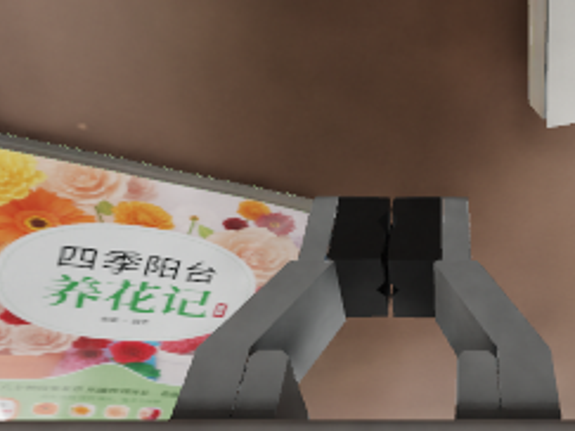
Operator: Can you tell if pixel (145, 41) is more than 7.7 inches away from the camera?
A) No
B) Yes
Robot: B) Yes
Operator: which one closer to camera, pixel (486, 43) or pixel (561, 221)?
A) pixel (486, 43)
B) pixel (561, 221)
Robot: A) pixel (486, 43)
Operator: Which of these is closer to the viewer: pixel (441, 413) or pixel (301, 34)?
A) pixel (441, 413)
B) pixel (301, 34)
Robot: B) pixel (301, 34)
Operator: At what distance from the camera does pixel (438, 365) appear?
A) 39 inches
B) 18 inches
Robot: B) 18 inches
